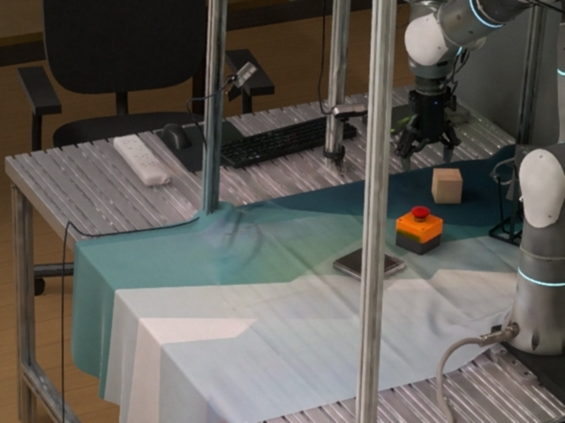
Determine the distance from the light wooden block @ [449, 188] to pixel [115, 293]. ~2.9 feet
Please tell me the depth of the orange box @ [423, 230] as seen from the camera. ~14.4 feet
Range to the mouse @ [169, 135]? ~16.0 feet
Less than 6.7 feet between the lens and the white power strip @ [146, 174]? no
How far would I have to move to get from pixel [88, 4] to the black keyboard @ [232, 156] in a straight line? ~3.0 feet
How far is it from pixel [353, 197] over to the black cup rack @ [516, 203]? ~1.4 feet
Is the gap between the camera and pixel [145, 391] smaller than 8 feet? no
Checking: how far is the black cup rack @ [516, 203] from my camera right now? ~14.5 feet
